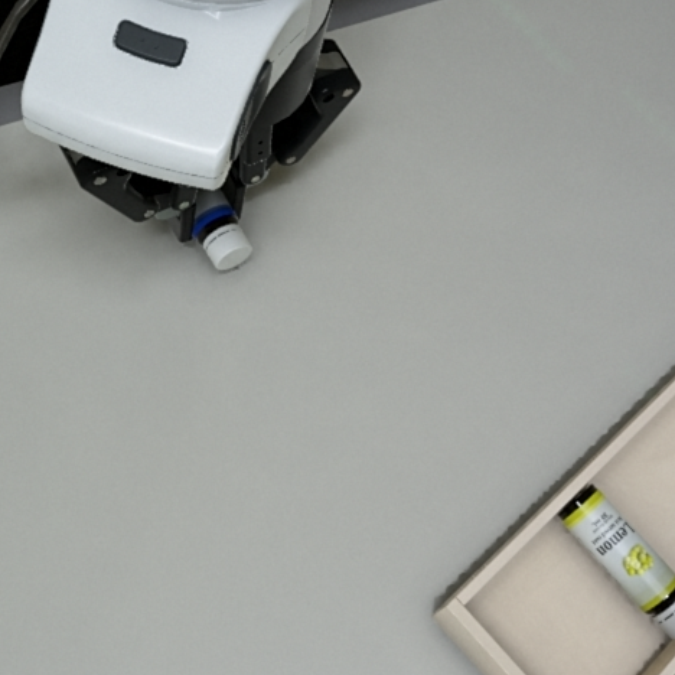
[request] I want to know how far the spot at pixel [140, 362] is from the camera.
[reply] 0.518 metres.
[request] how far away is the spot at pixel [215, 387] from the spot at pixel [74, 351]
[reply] 0.069 metres.
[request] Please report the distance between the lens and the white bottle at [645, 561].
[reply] 0.494 metres.
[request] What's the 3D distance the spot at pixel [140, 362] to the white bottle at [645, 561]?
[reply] 0.256 metres.
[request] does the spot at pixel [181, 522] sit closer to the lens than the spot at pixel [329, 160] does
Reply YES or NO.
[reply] YES.
